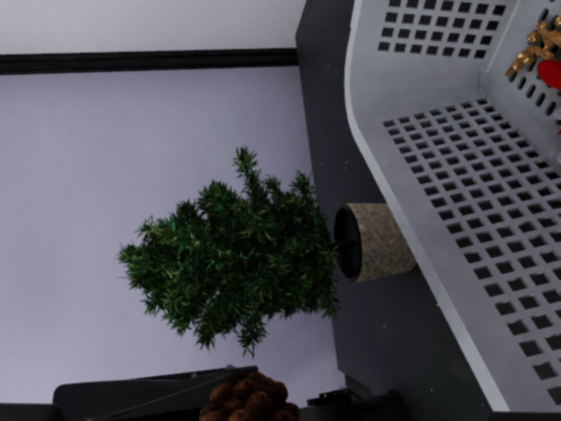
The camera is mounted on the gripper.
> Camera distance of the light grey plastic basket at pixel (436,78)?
312 millimeters
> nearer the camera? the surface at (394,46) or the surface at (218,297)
the surface at (394,46)
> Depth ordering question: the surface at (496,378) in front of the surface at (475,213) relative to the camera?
yes
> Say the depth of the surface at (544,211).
231 millimeters
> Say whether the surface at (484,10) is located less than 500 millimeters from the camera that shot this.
yes
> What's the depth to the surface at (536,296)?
199 millimeters
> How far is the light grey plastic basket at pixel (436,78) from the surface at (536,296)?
182 millimeters
